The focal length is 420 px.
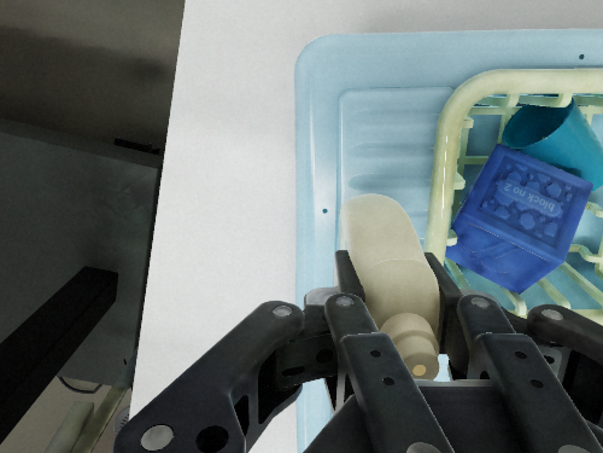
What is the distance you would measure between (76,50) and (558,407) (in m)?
1.06

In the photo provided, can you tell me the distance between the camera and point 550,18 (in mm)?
275

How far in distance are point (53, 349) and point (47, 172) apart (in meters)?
0.34

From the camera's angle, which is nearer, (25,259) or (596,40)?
(596,40)

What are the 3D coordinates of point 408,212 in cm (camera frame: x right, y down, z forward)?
(5.6, -0.8, 22.1)

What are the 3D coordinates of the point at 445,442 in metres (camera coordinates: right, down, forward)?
(0.024, 0.036, 0.071)

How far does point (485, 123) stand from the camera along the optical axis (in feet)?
0.86

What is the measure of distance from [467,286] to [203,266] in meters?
0.20

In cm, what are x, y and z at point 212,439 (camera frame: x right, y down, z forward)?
(-1.6, 3.9, 8.0)

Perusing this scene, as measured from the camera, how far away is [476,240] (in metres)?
0.23

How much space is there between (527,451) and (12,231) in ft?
3.20

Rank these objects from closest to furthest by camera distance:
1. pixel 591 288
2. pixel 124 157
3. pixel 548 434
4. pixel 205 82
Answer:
pixel 548 434
pixel 591 288
pixel 205 82
pixel 124 157

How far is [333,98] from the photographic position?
201 millimetres

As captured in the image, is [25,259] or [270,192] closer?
[270,192]

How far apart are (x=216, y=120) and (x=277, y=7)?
8.6 cm

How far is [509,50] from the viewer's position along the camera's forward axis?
19.3 cm

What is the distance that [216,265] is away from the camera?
1.137 ft

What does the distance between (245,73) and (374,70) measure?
12.4 centimetres

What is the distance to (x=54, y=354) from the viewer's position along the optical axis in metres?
0.66

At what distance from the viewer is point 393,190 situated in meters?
0.22

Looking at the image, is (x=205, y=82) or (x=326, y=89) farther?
(x=205, y=82)

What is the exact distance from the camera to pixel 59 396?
124.7 centimetres

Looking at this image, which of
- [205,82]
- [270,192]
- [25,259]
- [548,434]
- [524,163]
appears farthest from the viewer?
[25,259]
